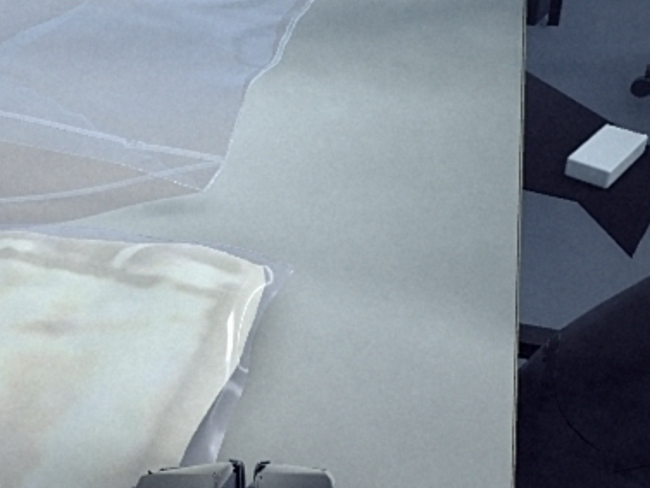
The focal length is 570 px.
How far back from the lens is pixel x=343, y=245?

14.8 cm or so.

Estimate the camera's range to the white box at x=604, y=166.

Estimated at 138.0 cm.

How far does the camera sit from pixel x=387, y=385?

It's 11.6 cm away.

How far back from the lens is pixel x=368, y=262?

I'd estimate 14.2 cm.

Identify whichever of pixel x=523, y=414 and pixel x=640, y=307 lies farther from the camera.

It would be pixel x=523, y=414.

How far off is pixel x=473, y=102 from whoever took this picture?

19.9 cm from the camera.

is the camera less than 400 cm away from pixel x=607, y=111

yes

